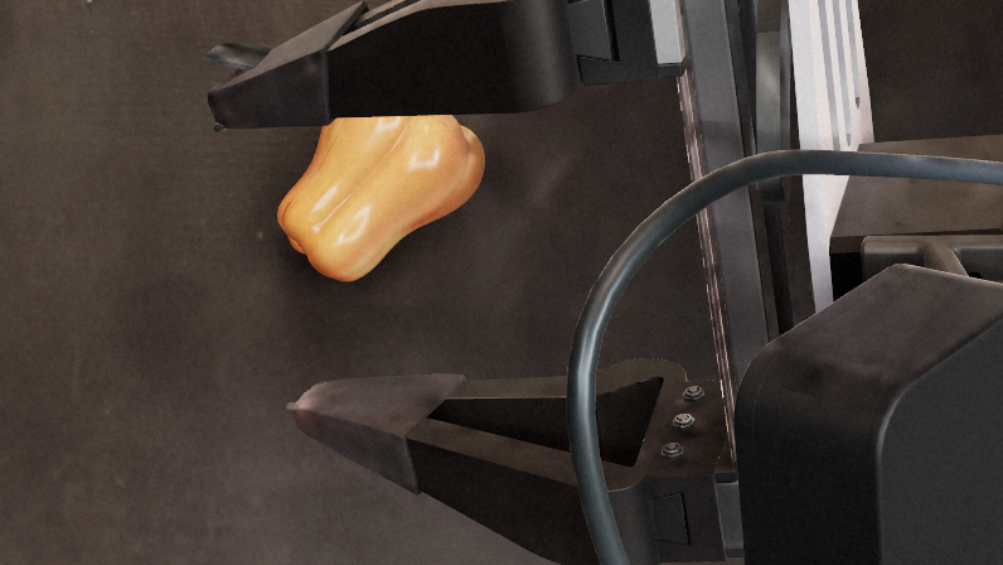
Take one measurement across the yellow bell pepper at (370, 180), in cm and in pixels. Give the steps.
Real span ≈ 6.0 cm
Opposite edges: (288, 240), (456, 120)
Span in the image = sqrt((456 - 288)^2 + (240 - 120)^2) = 206 px
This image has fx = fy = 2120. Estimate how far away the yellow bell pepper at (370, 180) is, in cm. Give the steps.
Distance = focal length * real span / span in the image = 2120 * 6.0 / 206 = 61.7 cm
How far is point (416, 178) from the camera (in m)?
0.606
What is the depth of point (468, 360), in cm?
65.0
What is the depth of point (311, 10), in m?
0.655
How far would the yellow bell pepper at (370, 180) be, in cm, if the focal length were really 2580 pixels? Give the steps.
Distance = focal length * real span / span in the image = 2580 * 6.0 / 206 = 75.1 cm
